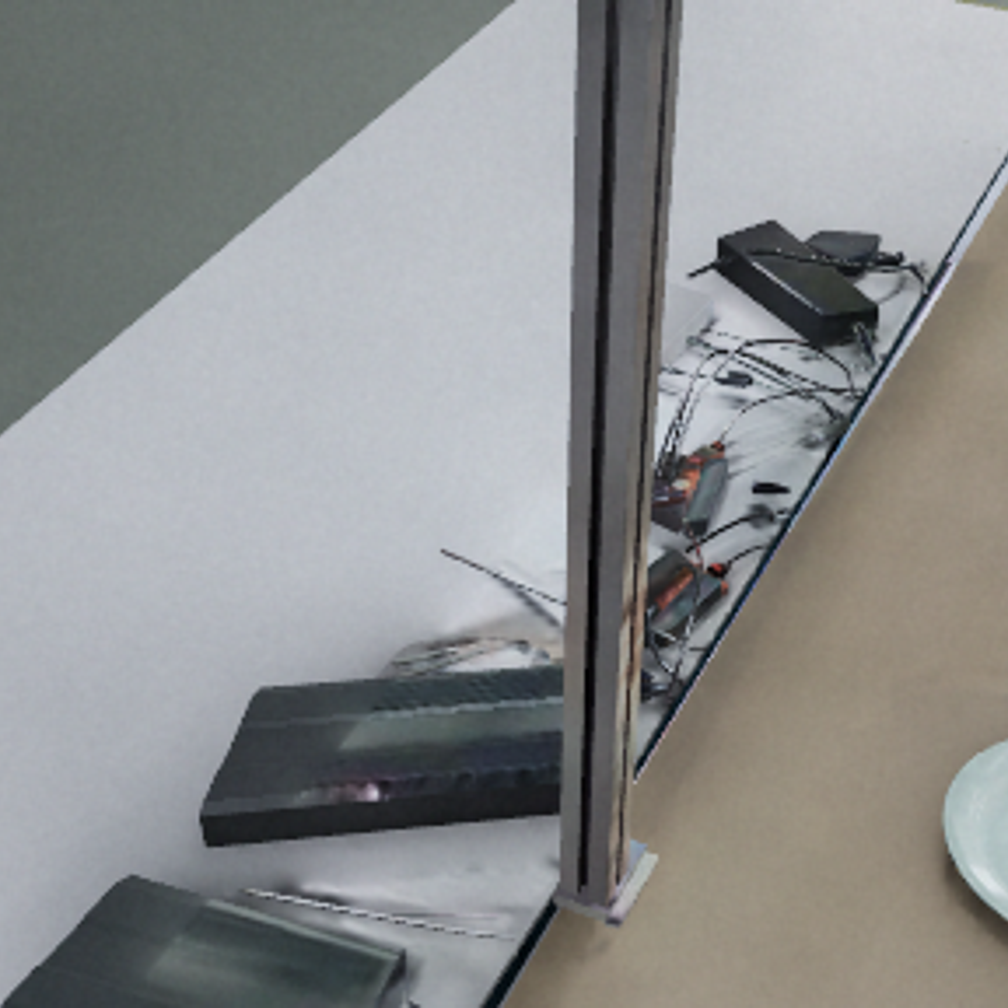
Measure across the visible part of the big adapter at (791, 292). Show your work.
True size ≈ 7.3 cm
Edge pixels: (773, 317), (815, 263)
Size in pixels = √((815 - 773)² + (317 - 263)²) = 68 px
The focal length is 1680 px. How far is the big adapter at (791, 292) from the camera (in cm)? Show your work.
Depth = focal length · true size / size in pixels = 1680 · 7.3 / 68 = 180.4 cm
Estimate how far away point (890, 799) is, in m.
1.28
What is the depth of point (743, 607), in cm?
144.8
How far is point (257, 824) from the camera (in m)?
1.27
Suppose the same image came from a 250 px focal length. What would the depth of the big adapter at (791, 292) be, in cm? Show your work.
Depth = focal length · true size / size in pixels = 250 · 7.3 / 68 = 26.8 cm
